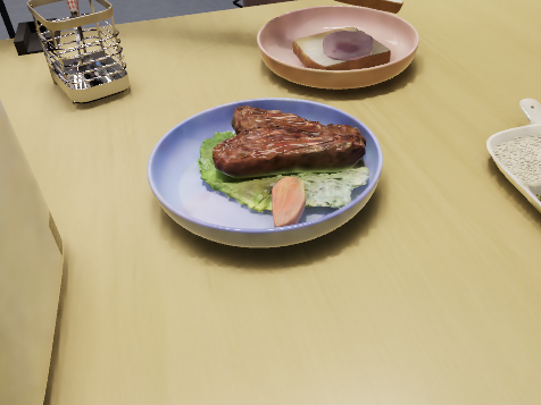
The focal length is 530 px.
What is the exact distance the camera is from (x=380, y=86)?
25.12 inches

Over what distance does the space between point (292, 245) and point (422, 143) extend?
0.199 metres

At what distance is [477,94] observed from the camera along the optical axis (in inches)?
24.09

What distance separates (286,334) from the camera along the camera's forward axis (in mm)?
368

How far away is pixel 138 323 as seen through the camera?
1.255 feet

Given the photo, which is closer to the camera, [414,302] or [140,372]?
[140,372]

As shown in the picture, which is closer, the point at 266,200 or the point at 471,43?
the point at 266,200

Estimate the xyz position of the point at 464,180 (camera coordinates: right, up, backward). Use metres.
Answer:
(0.182, 0.020, -0.489)

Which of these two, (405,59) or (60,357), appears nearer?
(60,357)

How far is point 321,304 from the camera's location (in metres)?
0.386

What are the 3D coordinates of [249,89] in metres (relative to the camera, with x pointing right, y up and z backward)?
(-0.026, 0.140, -0.649)

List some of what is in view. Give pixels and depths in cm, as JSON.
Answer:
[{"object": "wire cutlery holder", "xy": [121, 85], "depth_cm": 64.1}, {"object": "meat", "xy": [283, 151], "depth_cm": 47.8}]

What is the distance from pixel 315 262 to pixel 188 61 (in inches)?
16.12

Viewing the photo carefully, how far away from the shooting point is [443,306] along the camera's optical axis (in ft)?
1.242

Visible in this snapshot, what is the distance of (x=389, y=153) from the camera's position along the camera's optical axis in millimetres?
529

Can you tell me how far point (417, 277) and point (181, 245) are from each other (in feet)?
0.632

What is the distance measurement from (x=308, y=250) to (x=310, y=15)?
1.472ft

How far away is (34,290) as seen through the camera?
33.9cm
